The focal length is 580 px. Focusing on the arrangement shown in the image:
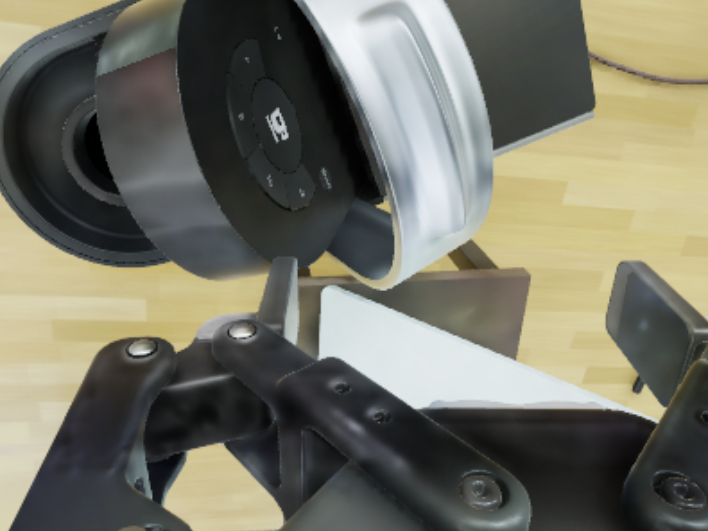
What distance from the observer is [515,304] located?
44.7cm

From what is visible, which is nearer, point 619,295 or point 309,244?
point 619,295

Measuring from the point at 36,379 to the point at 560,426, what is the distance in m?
0.649

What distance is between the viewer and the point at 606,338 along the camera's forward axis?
730 mm

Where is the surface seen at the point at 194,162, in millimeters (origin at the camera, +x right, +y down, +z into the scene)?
(-46, -30, 169)

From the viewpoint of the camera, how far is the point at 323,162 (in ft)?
0.817

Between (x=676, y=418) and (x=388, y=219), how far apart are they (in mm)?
169

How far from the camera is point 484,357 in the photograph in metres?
0.333

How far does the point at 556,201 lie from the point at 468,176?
51.9 cm

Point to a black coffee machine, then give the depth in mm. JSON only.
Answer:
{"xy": [172, 78], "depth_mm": 167}

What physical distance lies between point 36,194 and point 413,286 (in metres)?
0.247

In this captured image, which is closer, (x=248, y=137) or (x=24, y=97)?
(x=248, y=137)

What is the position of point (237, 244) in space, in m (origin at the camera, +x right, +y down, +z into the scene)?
(-0.037, -0.007, 0.187)

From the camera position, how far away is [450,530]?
0.070 m

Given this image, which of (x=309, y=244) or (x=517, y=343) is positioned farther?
(x=517, y=343)

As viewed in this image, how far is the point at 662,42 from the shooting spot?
0.582 metres

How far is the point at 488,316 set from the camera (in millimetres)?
448

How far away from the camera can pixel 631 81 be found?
59.4cm
